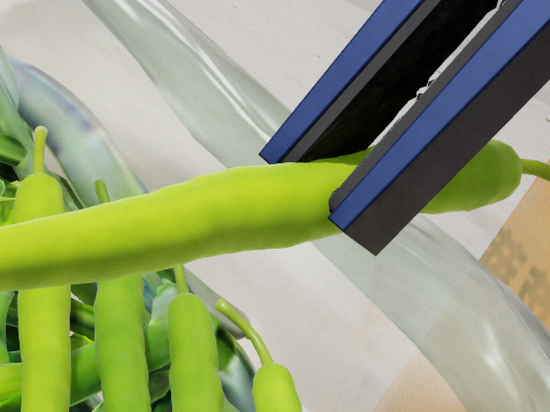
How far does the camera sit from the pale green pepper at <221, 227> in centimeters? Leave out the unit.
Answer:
39.8
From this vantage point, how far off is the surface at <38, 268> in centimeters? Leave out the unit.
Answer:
35.8
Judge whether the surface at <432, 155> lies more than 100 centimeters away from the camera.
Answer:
no
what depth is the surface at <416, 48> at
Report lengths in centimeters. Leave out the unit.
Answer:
43.3
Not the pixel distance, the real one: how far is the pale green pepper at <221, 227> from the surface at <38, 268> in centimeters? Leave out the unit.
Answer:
4.7
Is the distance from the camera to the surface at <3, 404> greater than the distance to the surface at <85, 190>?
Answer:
no
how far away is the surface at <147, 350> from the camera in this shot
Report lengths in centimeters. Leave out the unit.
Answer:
71.1
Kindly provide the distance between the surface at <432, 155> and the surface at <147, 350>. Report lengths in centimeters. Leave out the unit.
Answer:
29.3
